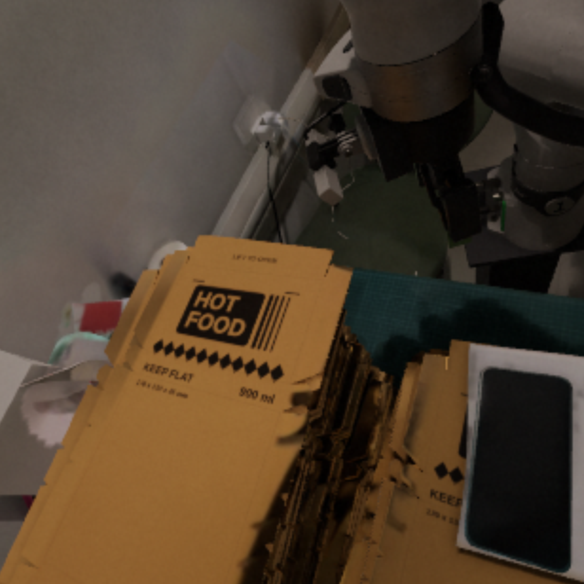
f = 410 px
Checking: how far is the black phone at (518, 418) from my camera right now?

About 39.0 cm.

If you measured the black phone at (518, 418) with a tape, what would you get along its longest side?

I'd put the black phone at (518, 418) at 16.4 cm.

